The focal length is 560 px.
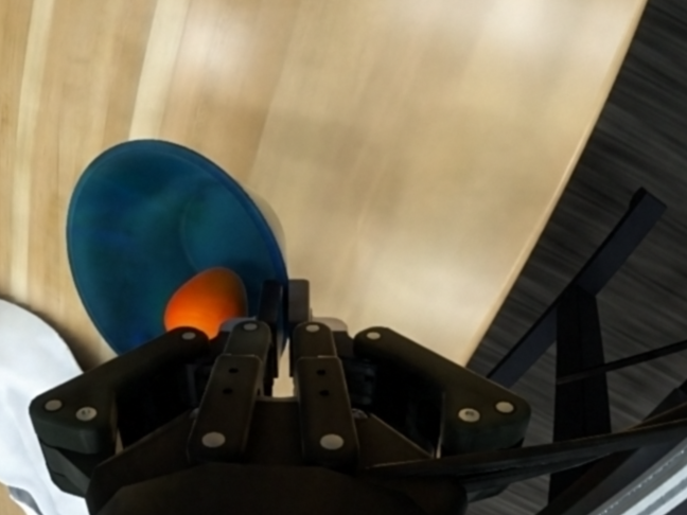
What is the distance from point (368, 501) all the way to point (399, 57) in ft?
0.897

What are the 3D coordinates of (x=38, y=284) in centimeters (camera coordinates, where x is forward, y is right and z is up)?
(49.1, -29.8, -2.9)

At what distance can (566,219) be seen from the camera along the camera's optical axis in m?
1.282

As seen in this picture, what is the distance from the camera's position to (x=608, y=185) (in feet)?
3.999

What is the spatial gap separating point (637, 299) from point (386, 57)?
1.236 metres

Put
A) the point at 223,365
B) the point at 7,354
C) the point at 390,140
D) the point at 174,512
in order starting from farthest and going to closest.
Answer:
the point at 7,354 > the point at 390,140 > the point at 223,365 > the point at 174,512

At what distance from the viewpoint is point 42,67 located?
394 mm

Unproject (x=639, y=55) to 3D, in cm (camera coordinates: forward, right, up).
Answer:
(108.7, 67.9, 44.5)

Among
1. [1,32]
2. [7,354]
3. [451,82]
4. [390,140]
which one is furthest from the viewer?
[7,354]

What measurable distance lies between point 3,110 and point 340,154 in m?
0.324

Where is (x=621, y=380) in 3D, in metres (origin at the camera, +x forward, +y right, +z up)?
(1.372, 0.759, -0.339)

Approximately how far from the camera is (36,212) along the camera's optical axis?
17.94 inches

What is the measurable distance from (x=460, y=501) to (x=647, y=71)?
127.9 centimetres

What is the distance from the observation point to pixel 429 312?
360mm

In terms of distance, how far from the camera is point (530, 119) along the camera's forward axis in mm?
294

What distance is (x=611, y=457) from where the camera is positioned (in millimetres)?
354

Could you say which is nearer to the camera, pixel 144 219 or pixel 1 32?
pixel 144 219

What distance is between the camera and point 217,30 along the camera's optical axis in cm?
33.5

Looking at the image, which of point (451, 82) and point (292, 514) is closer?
point (292, 514)

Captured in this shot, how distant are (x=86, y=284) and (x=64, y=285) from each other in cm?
26.3

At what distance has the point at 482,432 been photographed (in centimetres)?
12.4

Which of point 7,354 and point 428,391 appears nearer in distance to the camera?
point 428,391

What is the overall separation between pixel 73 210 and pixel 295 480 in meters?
0.202
